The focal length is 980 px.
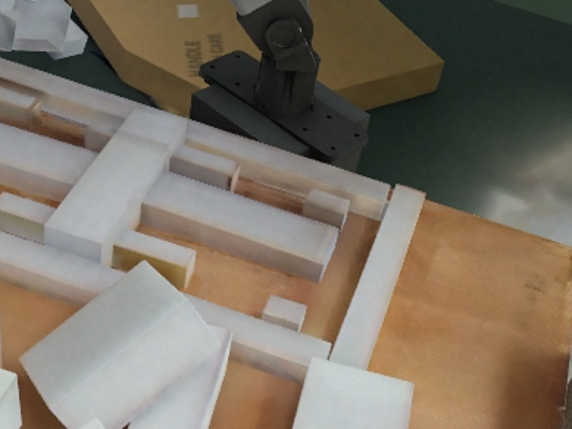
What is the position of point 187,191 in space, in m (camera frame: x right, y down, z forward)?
(-0.089, -0.021, 0.906)

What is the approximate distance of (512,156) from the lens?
2.231 m

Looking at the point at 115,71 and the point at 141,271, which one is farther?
the point at 115,71

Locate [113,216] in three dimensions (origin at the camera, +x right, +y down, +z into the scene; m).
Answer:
(-0.143, 0.002, 0.832)

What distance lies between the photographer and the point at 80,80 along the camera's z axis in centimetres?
217.5

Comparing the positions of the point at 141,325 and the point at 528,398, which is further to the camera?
the point at 528,398

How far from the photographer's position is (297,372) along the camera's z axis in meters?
0.779

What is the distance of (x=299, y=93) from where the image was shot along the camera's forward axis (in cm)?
104.4

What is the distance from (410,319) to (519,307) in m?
0.112

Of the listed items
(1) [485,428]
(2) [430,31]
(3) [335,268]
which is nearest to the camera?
(1) [485,428]

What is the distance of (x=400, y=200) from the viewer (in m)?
0.945

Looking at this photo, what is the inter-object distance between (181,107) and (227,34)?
9.19 inches

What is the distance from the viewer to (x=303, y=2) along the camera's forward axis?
0.985 metres

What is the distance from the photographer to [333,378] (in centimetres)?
73.6

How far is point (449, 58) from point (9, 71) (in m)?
1.686

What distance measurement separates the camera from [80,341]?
69.3 centimetres

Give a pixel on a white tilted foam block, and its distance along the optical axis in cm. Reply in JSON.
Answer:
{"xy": [133, 335], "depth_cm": 66.6}

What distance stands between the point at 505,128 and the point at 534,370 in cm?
154.5
